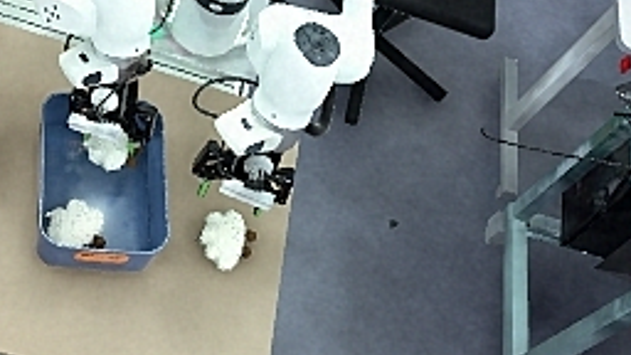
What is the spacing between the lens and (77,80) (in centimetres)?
143.2

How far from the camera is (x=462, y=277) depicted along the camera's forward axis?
9.693 ft

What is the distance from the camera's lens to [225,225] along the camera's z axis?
1637 millimetres

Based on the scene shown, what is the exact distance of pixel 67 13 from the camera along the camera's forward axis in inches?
55.04

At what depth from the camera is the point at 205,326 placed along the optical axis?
1579mm

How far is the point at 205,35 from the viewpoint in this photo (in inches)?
77.51

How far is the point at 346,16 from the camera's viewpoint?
4.880ft
